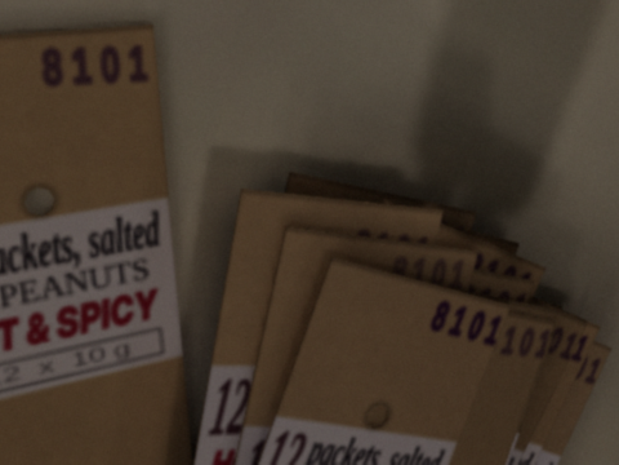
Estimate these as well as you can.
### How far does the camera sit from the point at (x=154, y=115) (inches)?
6.4 in

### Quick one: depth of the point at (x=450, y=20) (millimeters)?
187 mm

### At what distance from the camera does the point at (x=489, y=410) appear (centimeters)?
19.4 cm

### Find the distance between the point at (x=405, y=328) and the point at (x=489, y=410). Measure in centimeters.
3.1 cm

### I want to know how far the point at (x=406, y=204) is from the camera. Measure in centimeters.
18.3 cm

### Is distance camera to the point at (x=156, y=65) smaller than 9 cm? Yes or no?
No

